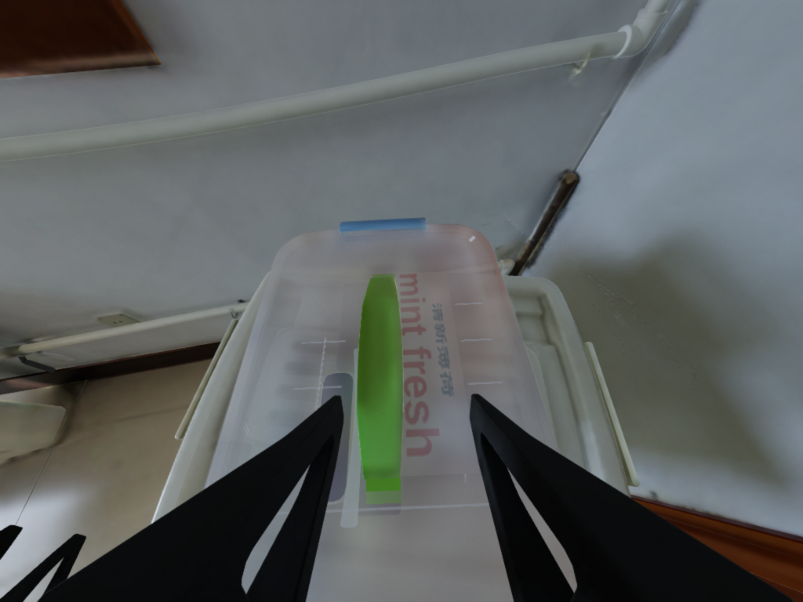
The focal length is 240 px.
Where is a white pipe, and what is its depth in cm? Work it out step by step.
Location: (530, 56)
Opposite edges: (67, 154), (658, 27)
Span in pixels = √((658 − 67)² + (154 − 27)²) = 604 px
Real span ≈ 85.9 cm
Depth = focal length × real span / span in pixels = 240 × 85.9 / 604 = 34.1 cm
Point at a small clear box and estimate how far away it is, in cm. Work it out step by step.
Location: (371, 226)
Opposite edges: (339, 227), (426, 223)
Span in pixels = √((426 − 339)² + (227 − 223)²) = 87 px
Real span ≈ 8.2 cm
Depth = focal length × real span / span in pixels = 240 × 8.2 / 87 = 22.6 cm
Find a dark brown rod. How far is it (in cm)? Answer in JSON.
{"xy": [549, 211], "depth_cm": 61.7}
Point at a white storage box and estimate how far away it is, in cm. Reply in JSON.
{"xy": [609, 406], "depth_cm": 28.7}
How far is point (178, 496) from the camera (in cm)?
25.2
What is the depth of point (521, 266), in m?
0.792
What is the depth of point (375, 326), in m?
0.155
